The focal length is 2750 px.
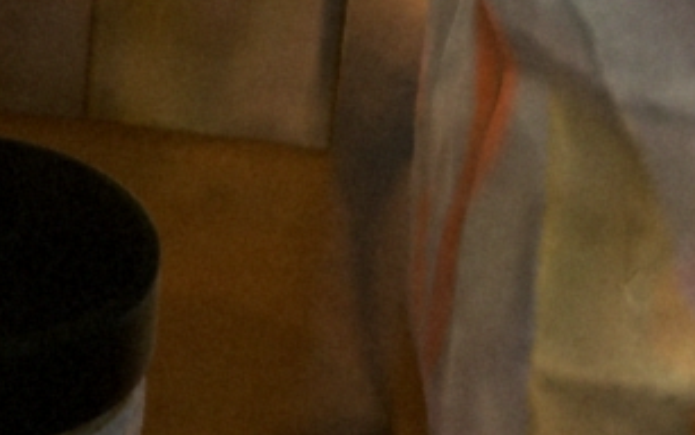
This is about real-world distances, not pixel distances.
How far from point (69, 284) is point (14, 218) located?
14 mm

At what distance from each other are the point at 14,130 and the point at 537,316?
15.5cm

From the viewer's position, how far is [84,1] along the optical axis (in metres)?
0.481

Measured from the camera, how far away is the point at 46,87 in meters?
0.489

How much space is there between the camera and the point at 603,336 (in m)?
0.358

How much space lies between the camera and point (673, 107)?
0.345m

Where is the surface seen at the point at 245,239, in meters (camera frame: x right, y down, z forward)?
(-0.017, 0.004, 0.465)

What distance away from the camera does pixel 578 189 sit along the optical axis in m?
0.354

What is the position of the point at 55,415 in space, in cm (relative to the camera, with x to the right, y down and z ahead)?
(-2.9, 2.0, 27.4)

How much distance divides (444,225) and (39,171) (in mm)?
93

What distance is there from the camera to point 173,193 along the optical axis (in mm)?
476

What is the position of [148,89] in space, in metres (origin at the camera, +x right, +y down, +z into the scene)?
(-0.035, -0.023, 0.488)

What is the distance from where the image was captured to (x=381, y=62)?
527 millimetres

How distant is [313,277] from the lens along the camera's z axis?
0.457 metres

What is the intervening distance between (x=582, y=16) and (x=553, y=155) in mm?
19

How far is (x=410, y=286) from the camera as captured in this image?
438mm

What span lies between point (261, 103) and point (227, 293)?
0.164 ft
